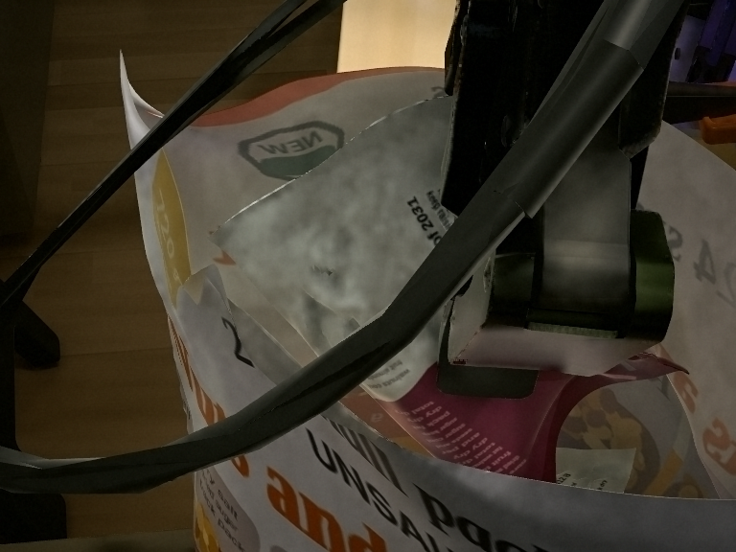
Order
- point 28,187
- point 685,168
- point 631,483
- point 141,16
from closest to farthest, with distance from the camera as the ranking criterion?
point 685,168, point 631,483, point 28,187, point 141,16

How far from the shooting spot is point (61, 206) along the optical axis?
6.123 ft

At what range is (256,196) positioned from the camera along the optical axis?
35.0cm

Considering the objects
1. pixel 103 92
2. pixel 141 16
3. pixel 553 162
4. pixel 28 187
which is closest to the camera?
pixel 553 162

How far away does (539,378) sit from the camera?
292 millimetres

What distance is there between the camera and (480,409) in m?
0.28

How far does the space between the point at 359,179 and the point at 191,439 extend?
0.14 metres

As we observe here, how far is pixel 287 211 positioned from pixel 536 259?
0.343 ft

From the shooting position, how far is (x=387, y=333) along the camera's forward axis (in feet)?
0.37

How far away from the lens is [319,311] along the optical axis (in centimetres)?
28.2

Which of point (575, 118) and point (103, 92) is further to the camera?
point (103, 92)

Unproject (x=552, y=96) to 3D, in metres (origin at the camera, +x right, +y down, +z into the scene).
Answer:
(0.017, -0.017, 0.110)

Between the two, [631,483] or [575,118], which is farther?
[631,483]

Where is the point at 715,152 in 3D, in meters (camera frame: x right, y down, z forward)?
(0.207, -0.073, 0.706)

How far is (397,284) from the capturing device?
26.7cm

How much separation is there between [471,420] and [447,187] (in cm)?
8.5

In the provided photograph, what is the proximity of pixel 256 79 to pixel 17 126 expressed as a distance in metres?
0.50

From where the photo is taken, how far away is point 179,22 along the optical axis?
7.075 ft

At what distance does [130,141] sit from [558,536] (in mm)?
156

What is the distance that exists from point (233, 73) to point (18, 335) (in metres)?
1.39

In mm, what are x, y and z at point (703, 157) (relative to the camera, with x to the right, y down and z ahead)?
(81, -29, 286)

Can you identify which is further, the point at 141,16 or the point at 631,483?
the point at 141,16

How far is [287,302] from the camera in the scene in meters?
0.28
